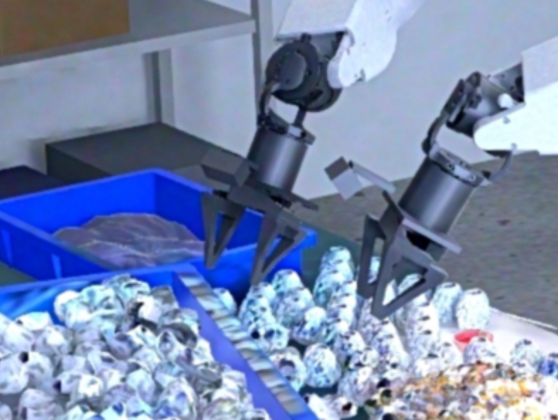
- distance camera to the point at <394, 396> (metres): 3.38
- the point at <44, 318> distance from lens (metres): 3.58
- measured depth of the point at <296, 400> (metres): 3.26
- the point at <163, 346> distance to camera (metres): 3.40
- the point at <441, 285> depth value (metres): 3.70
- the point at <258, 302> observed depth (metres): 3.69
